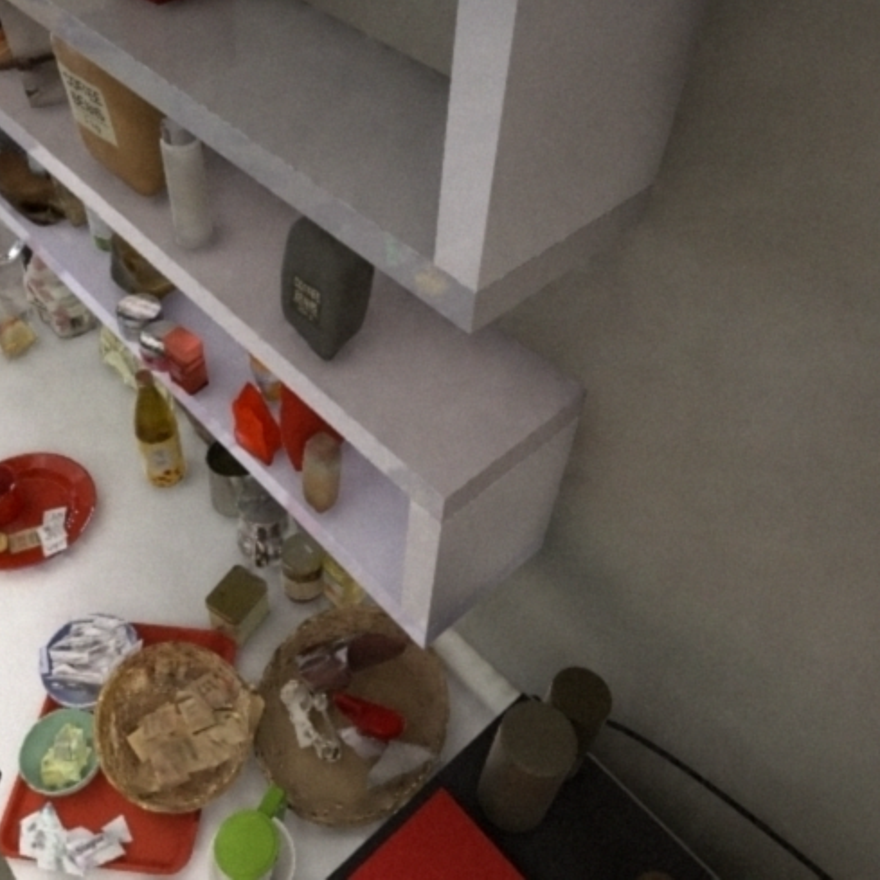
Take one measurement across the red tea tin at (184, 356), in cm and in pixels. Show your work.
Actual span ≈ 9.3 cm
Edges: (178, 327), (193, 395)
Span in pixels = √((193 - 178)² + (395 - 327)²) = 70 px
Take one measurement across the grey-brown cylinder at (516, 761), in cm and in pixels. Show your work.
Actual span ≈ 6.3 cm
Edges: (491, 749), (561, 784)
Span in pixels = √((561 - 491)² + (784 - 749)²) = 78 px
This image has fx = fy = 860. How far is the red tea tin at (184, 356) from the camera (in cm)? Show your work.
Depth = focal length · actual span / span in pixels = 860 · 9.3 / 70 = 114.3 cm
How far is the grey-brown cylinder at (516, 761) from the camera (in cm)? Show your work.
Depth = focal length · actual span / span in pixels = 860 · 6.3 / 78 = 69.5 cm
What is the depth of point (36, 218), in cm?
140.3
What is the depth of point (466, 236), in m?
0.56
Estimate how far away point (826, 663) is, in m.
0.77
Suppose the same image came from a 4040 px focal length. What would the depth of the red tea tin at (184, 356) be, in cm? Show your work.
Depth = focal length · actual span / span in pixels = 4040 · 9.3 / 70 = 536.7 cm
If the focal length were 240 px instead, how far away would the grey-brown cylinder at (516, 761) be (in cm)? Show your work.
Depth = focal length · actual span / span in pixels = 240 · 6.3 / 78 = 19.4 cm
